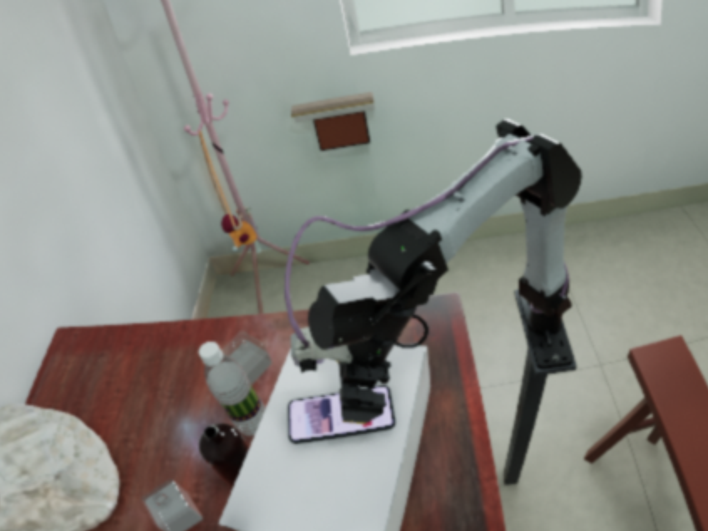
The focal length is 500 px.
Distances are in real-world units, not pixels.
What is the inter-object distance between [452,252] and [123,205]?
1.382 m

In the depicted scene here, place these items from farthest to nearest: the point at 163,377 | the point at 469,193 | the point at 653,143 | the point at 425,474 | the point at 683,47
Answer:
the point at 653,143
the point at 683,47
the point at 163,377
the point at 425,474
the point at 469,193

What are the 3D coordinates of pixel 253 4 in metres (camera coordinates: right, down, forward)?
(-0.346, -0.901, 1.555)

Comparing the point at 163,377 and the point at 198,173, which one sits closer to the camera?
the point at 163,377

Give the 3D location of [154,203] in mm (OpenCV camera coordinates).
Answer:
(-778, -234, 1851)

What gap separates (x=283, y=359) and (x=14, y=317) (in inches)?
26.37

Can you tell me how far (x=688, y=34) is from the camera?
160.0cm

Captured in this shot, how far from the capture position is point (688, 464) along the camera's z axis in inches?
35.95

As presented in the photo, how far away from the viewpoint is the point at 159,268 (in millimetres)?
1838

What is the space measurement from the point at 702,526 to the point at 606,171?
64.93 inches

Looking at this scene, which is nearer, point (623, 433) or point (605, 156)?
point (623, 433)

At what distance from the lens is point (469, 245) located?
2284mm

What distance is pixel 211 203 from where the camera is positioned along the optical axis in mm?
2138

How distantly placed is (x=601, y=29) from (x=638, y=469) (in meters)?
1.578

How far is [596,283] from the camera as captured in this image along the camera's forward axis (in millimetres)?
1971

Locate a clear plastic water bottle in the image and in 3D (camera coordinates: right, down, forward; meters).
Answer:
(245,414), at (-0.182, 0.255, 0.818)

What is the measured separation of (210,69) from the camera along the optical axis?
171.6cm

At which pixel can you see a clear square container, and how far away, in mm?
(169, 500), 722 mm

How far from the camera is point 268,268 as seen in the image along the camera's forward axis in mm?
2399
